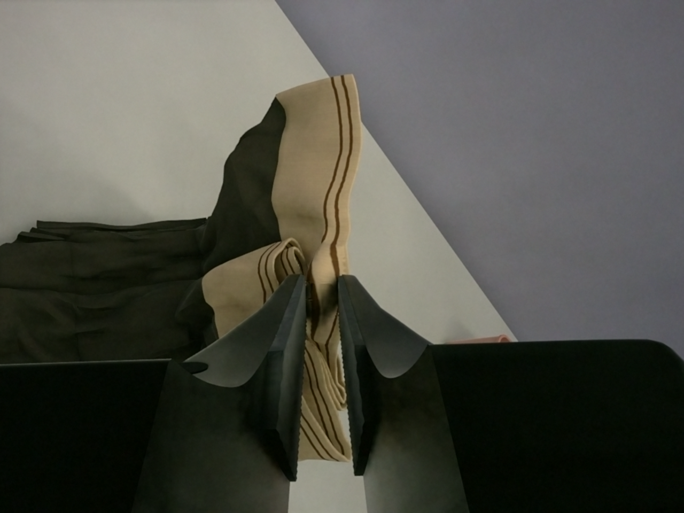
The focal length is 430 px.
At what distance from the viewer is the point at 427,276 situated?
57.0cm

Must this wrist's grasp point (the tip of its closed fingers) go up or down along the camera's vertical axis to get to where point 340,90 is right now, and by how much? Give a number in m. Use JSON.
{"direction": "up", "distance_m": 0.068}

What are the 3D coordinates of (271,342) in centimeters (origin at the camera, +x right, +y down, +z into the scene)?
(-1.4, 1.7, 8.6)

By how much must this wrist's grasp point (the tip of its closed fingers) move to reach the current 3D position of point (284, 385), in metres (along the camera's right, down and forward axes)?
(-0.004, 0.020, -0.059)

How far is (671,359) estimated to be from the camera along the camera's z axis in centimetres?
3.5

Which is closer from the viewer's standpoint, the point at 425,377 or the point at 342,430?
the point at 425,377

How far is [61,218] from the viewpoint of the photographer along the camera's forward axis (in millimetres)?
258

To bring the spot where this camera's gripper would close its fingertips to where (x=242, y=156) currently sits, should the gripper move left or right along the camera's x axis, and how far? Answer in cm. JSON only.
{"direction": "left", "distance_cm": 3.9}

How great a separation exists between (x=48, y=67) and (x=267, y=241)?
19.7 centimetres

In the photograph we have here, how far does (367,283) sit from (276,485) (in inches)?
15.04

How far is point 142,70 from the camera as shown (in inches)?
12.34

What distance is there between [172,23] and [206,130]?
8.5cm

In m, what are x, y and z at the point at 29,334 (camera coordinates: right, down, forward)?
(-0.159, 0.040, 0.220)

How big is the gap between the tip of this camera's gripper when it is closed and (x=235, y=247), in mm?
93

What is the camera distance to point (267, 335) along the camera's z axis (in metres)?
0.091

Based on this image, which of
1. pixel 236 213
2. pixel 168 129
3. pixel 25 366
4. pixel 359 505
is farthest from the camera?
pixel 359 505

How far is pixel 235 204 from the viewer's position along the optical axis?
0.203 meters

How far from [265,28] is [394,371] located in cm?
43.2

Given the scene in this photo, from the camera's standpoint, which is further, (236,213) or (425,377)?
(236,213)

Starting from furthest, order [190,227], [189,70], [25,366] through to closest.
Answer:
[189,70] > [190,227] > [25,366]

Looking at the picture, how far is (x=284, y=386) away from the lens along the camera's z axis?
0.083m

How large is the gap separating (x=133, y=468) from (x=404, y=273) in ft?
1.674

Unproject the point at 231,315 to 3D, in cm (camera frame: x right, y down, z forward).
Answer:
(-4.8, 2.5, 18.6)

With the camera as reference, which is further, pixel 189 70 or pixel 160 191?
pixel 189 70

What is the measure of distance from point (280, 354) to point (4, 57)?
0.282 metres

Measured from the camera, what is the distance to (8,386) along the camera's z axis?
3.2 centimetres

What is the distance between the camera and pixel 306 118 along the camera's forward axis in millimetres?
176
